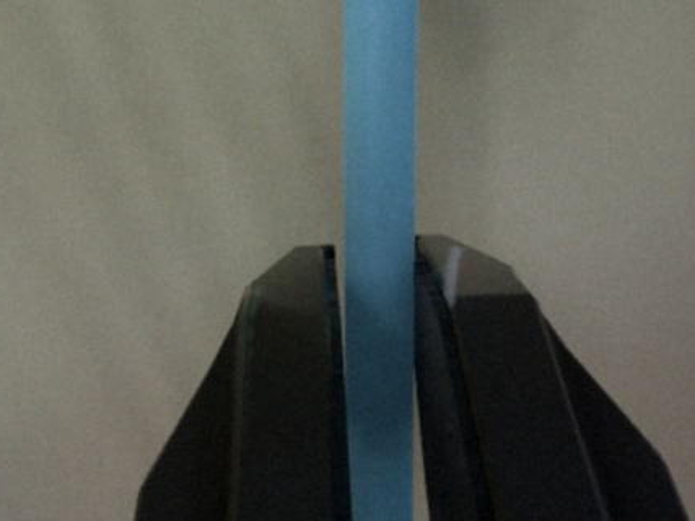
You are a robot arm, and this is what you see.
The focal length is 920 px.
the surface at [339, 339] depth value = 7.7 centimetres
the surface at [541, 373] depth value = 7.0 centimetres
the surface at [256, 472] depth value = 6.4 centimetres
the surface at [391, 302] depth value = 9.5 centimetres
